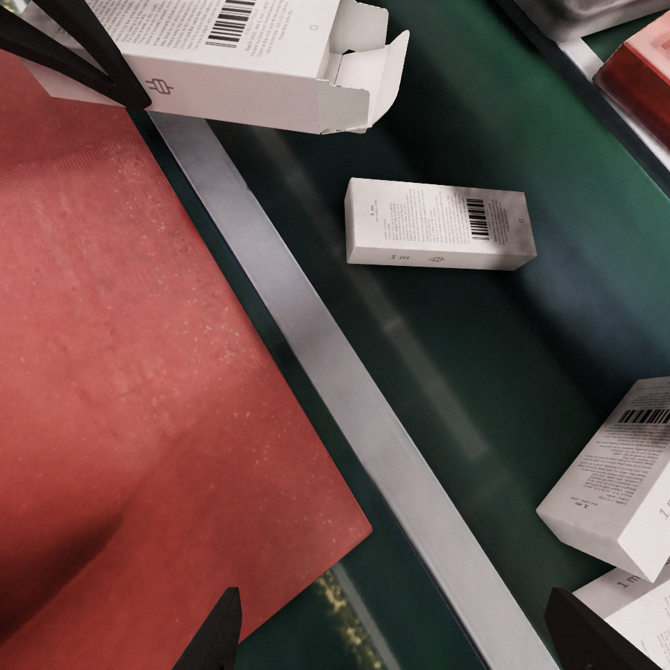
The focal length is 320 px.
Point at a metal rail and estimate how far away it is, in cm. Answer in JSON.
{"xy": [310, 322], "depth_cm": 23.9}
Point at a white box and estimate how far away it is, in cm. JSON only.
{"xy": [389, 218], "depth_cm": 25.1}
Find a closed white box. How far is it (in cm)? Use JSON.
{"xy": [641, 480], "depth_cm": 19.9}
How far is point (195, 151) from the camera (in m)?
0.262
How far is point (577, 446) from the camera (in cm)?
25.6
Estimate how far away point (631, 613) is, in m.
0.202
